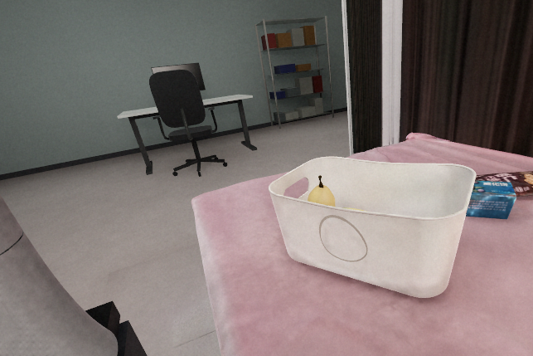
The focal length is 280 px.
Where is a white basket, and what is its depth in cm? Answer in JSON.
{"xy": [415, 228], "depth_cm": 27.1}
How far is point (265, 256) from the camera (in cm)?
43.1
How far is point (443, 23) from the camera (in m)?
0.912
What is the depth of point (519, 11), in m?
0.656
